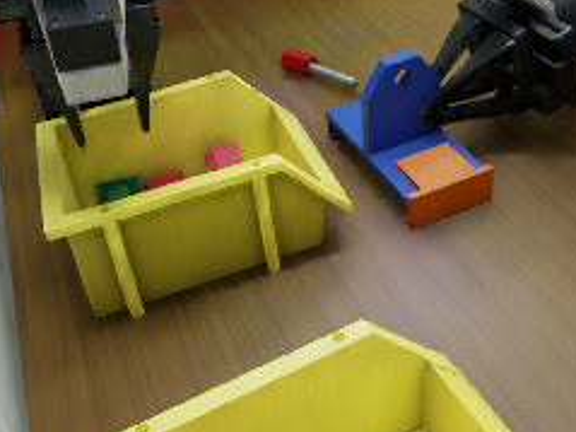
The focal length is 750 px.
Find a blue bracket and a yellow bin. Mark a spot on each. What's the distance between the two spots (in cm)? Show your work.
Blue bracket: at (413, 153), depth ≈ 50.8 cm
Yellow bin: at (215, 216), depth ≈ 43.6 cm
Offset across the image ≈ 13.1 cm
Depth offset = 50.8 - 43.6 = 7.2 cm
Straight-line distance = sqrt(offset across the image^2 + depth offset^2) = sqrt(13.1^2 + 7.2^2) = 14.9 cm
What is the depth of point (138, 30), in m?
0.42
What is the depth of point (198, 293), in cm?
45.4
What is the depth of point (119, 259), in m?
0.42
